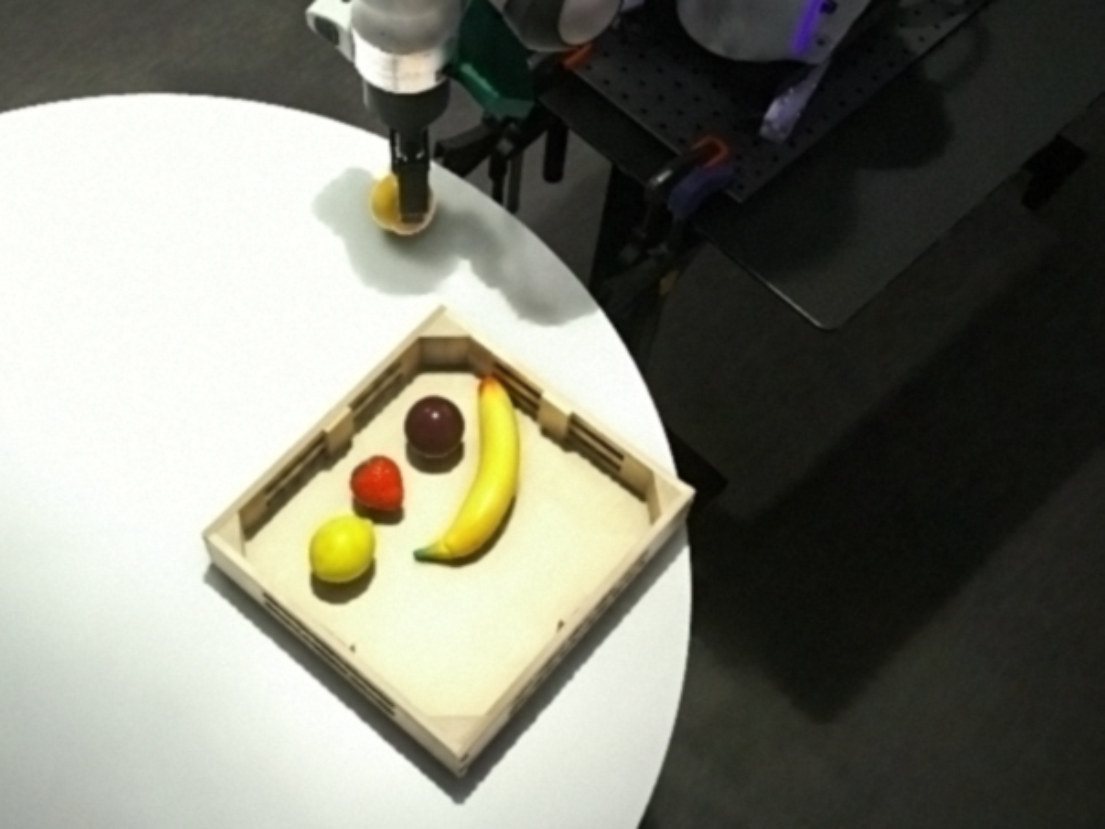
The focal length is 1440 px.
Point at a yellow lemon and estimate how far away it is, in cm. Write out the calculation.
Location: (343, 562)
Edges: (309, 549), (375, 549)
Apparent size = 375 - 309 = 66 px
Actual size: about 5.4 cm
Depth = focal length * actual size / apparent size = 1440 * 5.4 / 66 = 117.8 cm
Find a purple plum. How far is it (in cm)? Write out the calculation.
Location: (438, 434)
Edges: (412, 448), (455, 405)
Apparent size = sqrt((455 - 412)^2 + (448 - 405)^2) = 61 px
Actual size: about 5.2 cm
Depth = focal length * actual size / apparent size = 1440 * 5.2 / 61 = 122.8 cm
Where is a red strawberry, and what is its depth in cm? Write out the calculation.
Location: (375, 482)
Edges: (376, 455), (376, 508)
Apparent size = 508 - 455 = 53 px
Actual size: about 4.5 cm
Depth = focal length * actual size / apparent size = 1440 * 4.5 / 53 = 122.3 cm
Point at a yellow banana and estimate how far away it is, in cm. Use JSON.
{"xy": [494, 443], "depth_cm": 123.3}
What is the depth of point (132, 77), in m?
2.477
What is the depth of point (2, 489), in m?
1.261
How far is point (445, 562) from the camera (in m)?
1.217
